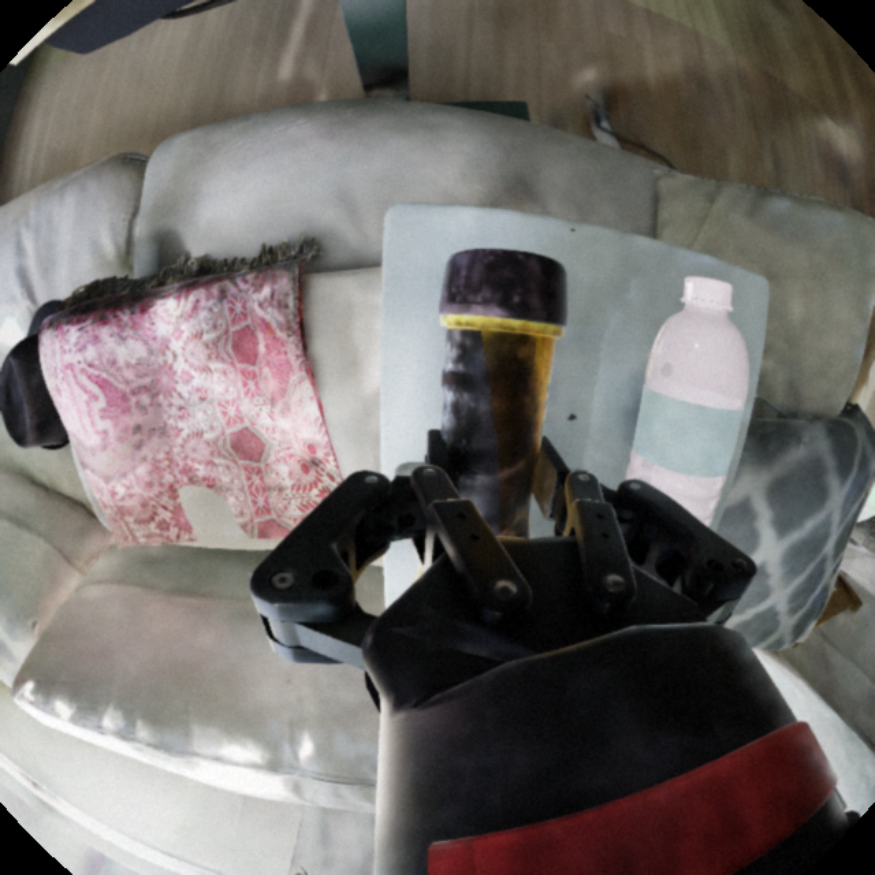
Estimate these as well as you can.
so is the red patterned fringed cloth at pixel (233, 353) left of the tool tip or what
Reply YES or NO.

YES.

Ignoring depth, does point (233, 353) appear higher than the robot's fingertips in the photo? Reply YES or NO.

YES.

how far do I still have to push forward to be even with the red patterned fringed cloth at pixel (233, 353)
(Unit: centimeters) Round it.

25 centimeters.

